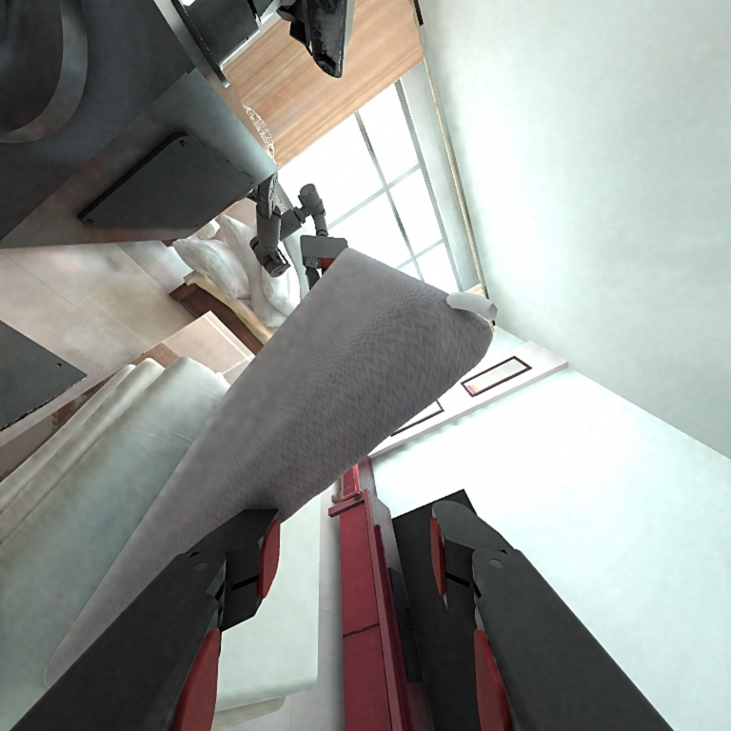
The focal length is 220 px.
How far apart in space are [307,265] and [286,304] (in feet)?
3.363

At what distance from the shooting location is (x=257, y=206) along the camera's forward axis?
692 mm

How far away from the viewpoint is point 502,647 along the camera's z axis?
0.072 m

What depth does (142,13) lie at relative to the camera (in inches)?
5.85

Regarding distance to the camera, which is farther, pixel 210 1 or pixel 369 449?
pixel 210 1

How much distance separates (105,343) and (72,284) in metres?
0.344

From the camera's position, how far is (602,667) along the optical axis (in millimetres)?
67

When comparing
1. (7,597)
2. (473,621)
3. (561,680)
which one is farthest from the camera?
(7,597)

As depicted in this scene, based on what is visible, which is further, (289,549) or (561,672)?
(289,549)

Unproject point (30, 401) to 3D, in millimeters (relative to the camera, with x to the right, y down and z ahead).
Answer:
(-842, 90, 562)

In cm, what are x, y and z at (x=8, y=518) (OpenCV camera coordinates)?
(-58.9, 25.2, 36.8)

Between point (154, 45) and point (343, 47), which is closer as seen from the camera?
point (154, 45)

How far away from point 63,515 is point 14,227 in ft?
1.527

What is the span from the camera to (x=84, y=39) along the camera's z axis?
0.135 metres

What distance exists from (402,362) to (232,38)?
418 mm

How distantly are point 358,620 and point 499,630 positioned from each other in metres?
2.043

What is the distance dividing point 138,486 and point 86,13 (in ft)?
2.187

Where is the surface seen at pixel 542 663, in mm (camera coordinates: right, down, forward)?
(54, 91, 68)

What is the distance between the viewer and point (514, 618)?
0.082 metres

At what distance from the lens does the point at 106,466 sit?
0.450 meters

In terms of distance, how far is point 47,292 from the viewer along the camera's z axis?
1.031 metres

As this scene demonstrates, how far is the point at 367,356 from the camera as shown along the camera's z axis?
127 mm

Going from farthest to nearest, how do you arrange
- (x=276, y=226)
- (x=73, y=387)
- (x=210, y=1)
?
(x=73, y=387), (x=276, y=226), (x=210, y=1)
